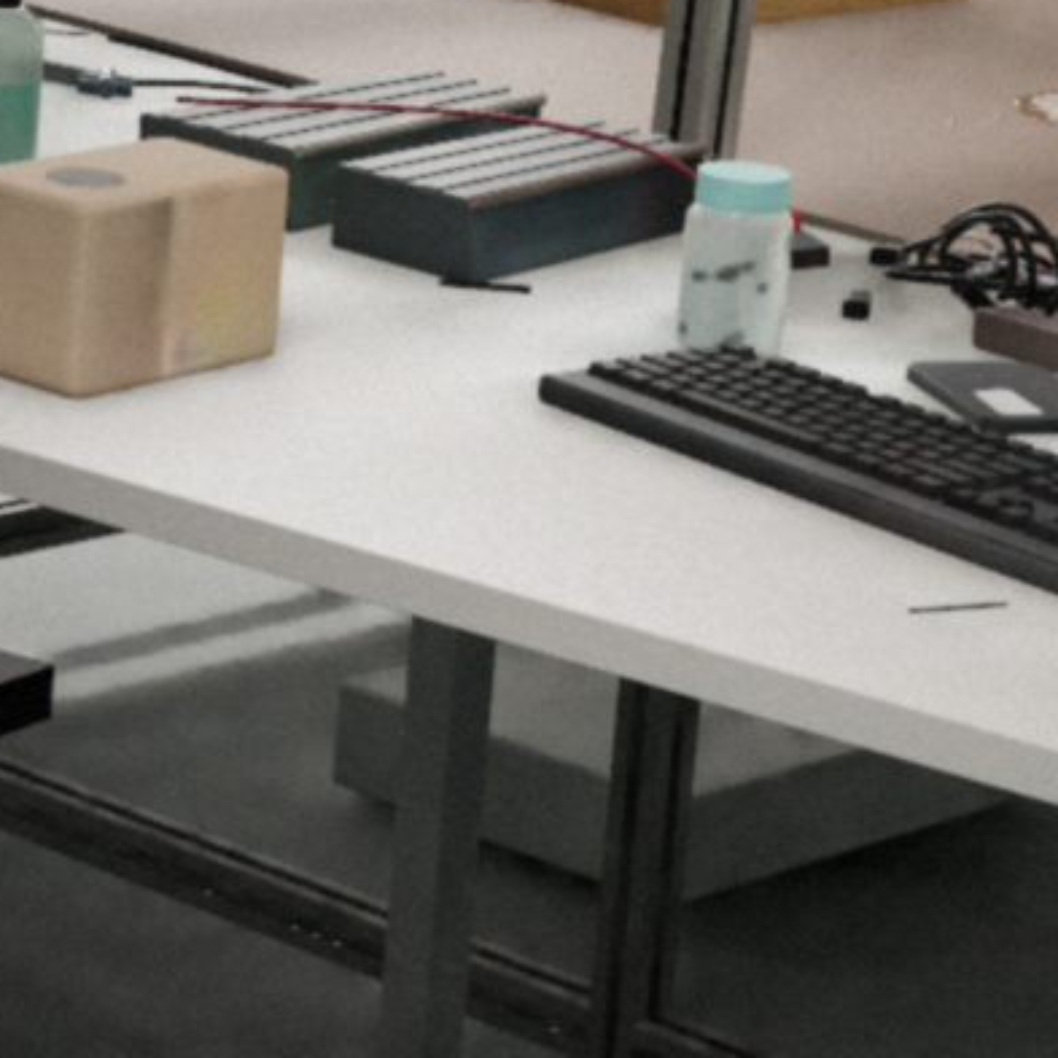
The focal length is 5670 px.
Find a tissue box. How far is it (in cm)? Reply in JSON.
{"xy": [176, 300], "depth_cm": 294.6}
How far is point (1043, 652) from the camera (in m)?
2.629
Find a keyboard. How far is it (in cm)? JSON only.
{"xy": [862, 437], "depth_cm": 290.0}
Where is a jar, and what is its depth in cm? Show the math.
Position in the image: (752, 227)
Edges: (684, 252), (791, 262)
Apparent size = sqrt((791 - 684)^2 + (262 - 252)^2) = 107 px
Real size ≈ 5.9 cm
Depth = focal length * real size / apparent size = 5670 * 5.9 / 107 = 312.6 cm
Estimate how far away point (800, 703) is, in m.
2.561
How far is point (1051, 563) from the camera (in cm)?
272.0
